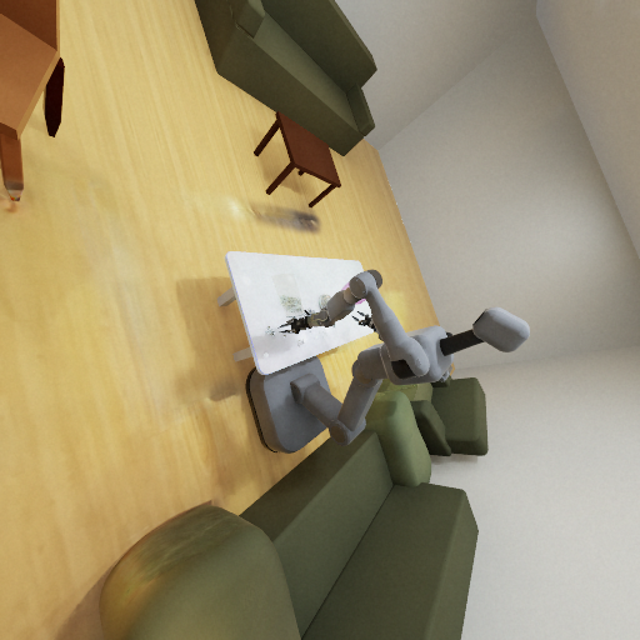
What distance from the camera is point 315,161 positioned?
7.449 ft

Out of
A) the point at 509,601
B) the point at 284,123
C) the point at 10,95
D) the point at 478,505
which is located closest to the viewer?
the point at 10,95

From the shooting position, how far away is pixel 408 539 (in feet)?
4.34

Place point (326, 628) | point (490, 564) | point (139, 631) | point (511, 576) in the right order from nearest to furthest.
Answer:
point (139, 631)
point (326, 628)
point (511, 576)
point (490, 564)

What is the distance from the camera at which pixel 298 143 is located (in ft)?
7.00

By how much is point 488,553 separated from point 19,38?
3275 mm

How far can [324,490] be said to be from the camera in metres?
1.34

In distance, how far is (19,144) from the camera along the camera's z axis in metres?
0.86

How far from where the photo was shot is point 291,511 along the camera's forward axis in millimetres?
1237

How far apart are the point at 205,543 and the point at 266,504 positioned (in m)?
0.57

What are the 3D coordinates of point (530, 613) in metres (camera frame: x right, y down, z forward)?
(0.986, 1.372, 1.105)

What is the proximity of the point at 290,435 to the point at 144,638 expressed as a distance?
0.90 m

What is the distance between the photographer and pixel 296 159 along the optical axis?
6.711 ft

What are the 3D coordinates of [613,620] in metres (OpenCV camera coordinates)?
(1.249, 1.281, 1.006)

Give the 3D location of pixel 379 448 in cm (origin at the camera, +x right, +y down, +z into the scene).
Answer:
(45.1, 97.3, 179.3)

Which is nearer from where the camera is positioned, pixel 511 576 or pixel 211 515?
pixel 211 515

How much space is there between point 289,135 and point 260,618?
2906 mm

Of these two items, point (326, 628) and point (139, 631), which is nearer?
point (139, 631)

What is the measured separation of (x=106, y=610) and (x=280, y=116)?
302.5cm

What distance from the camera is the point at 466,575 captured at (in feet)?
4.05

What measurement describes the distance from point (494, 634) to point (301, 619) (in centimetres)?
87.9

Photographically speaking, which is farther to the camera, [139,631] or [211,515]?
[211,515]

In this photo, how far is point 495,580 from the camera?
1.27 m
